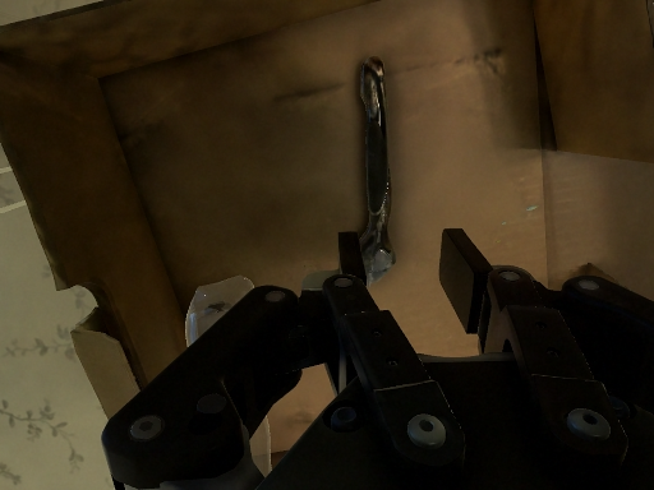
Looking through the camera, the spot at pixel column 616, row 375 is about 12.2 cm away.
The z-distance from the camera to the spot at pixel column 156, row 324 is 26.1 cm.
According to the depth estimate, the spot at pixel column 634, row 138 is 19.5 cm from the camera.
